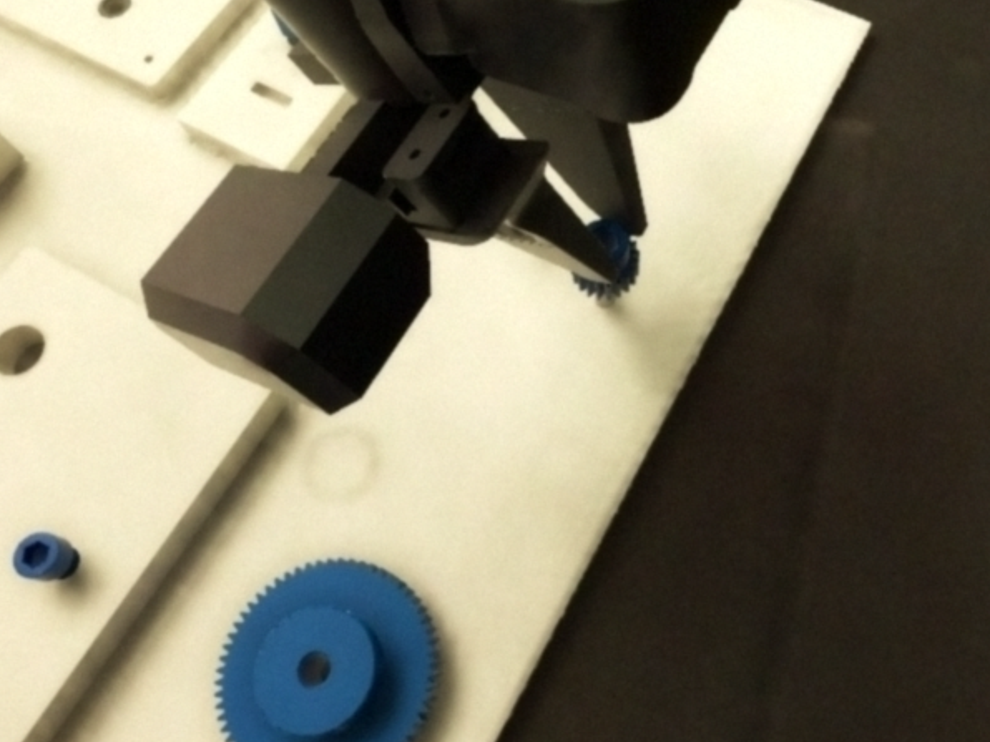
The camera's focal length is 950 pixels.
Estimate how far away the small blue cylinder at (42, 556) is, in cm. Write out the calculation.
Real span ≈ 1.8 cm
Endpoints: (16, 548), (77, 568)
Span in pixels = √((77 - 16)² + (568 - 548)²) = 64 px
Distance = focal length · real span / span in pixels = 950 · 1.8 / 64 = 26.7 cm
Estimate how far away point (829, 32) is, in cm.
37.3
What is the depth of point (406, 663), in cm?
26.8
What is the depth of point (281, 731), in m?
0.261
